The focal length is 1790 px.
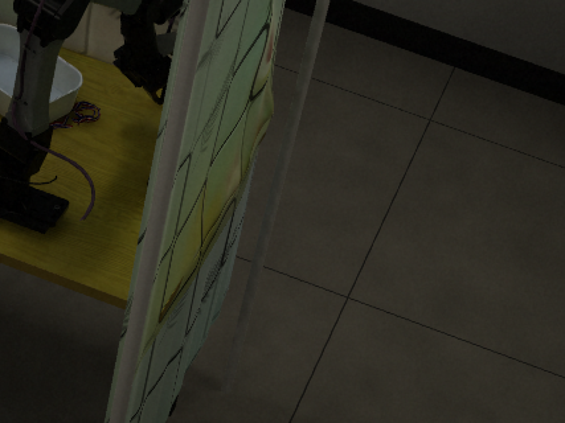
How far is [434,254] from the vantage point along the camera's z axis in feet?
14.505

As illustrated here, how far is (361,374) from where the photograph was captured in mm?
4048

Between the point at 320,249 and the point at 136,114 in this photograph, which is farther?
the point at 320,249

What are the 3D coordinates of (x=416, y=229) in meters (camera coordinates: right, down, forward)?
(0.335, 0.045, 4.482)

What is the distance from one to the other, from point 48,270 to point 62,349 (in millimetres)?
945

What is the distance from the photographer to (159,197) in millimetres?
2474

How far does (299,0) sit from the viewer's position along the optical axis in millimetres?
5103

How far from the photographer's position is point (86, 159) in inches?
127.95

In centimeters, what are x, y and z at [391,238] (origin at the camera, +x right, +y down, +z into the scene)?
(26.9, 6.7, 443.5)

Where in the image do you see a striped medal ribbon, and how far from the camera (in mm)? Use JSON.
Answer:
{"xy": [87, 116], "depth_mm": 3320}

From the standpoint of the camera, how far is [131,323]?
2.631m

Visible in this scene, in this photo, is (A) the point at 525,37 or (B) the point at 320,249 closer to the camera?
(B) the point at 320,249

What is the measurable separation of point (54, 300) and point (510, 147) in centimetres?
142.5

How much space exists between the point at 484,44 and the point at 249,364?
1442 mm

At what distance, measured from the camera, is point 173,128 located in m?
2.397

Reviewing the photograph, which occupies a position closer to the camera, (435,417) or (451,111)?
(435,417)

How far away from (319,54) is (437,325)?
1.072 metres

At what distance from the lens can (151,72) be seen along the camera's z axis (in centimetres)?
319.5
